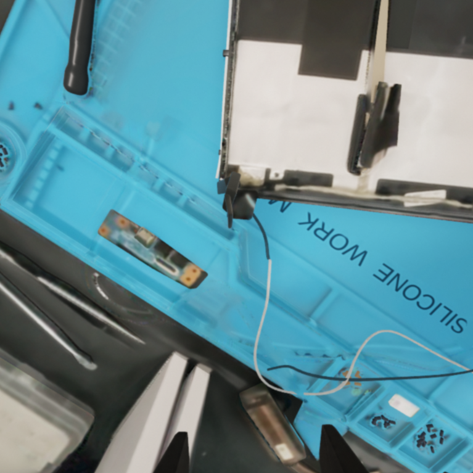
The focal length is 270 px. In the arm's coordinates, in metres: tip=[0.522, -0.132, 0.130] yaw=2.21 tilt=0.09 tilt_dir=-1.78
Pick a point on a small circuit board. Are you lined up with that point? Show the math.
Small circuit board: at (177, 272)
Where the gripper would land: (255, 282)
Offset right in the picture ≈ -0.054 m
Offset up in the picture ≈ 0.006 m
Picture right, in the arm's axes = (cos(yaw), sin(yaw)) = (cos(2.21), sin(2.21)) = (-0.597, 0.803)
Picture up, in the arm's axes = (-sin(yaw), cos(yaw)) = (-0.803, -0.597)
Move = offset right * picture right + offset up * picture up = -0.054 * (-0.597, 0.803) + 0.006 * (-0.803, -0.597) = (0.027, -0.047) m
Target = tip + move = (0.522, -0.132) + (0.027, -0.047) = (0.549, -0.179) m
Distance to move = sqrt(0.027^2 + (-0.047)^2) = 0.054 m
Lined up (within 0.02 m)? 0.054 >= 0.02, so no
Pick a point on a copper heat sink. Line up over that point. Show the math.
Copper heat sink: at (267, 411)
Where the gripper would land: (255, 282)
Offset right in the picture ≈ 0.011 m
Offset up in the picture ≈ -0.102 m
Picture right, in the arm's axes = (cos(yaw), sin(yaw)) = (cos(2.21), sin(2.21)) = (-0.597, 0.803)
Picture up, in the arm's axes = (-sin(yaw), cos(yaw)) = (-0.803, -0.597)
Move = offset right * picture right + offset up * picture up = 0.011 * (-0.597, 0.803) + (-0.102) * (-0.803, -0.597) = (0.075, 0.070) m
Target = tip + move = (0.522, -0.132) + (0.075, 0.070) = (0.597, -0.062) m
Distance to move = sqrt(0.075^2 + 0.070^2) = 0.103 m
Lined up already (within 0.02 m)? 0.103 >= 0.02, so no
